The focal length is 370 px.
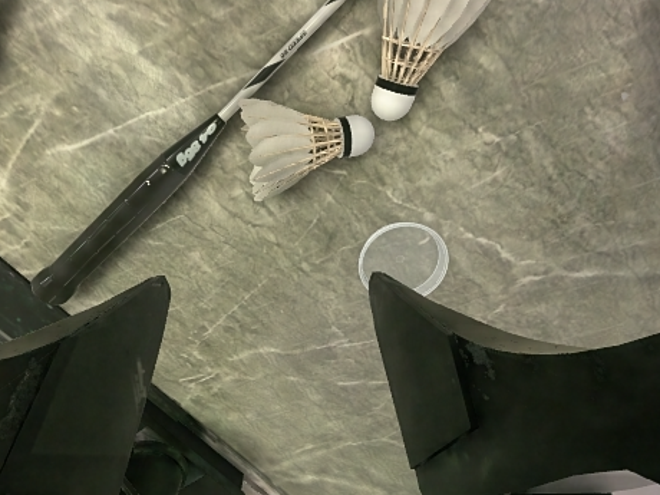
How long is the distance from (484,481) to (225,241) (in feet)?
0.79

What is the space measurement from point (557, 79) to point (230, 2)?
0.22 metres

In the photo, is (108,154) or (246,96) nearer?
(246,96)

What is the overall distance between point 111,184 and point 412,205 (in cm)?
23.1

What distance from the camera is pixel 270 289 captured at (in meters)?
0.30

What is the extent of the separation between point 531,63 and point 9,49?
13.75 inches

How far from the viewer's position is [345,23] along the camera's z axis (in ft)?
0.77

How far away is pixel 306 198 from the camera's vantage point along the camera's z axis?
0.909 feet

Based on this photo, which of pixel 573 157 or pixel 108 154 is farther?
pixel 573 157

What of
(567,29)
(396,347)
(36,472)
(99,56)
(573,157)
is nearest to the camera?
(36,472)

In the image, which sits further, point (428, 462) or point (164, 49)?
point (164, 49)

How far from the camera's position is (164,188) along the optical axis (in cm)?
24.1

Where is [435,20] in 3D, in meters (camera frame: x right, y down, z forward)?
(0.053, -0.119, 0.199)

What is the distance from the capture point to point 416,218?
0.29 m

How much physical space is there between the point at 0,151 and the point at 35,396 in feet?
0.90

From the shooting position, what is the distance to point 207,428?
0.36 metres

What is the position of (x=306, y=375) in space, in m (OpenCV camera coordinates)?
(-0.025, 0.118, 0.341)

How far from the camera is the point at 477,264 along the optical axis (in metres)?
0.31

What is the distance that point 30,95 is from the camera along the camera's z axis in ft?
0.76

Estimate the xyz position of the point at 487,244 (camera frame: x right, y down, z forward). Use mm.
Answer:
(118, -3, 303)

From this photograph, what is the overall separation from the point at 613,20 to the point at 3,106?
410 millimetres

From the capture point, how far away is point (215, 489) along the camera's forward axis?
0.35m

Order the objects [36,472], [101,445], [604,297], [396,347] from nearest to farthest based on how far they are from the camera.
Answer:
[36,472]
[101,445]
[396,347]
[604,297]
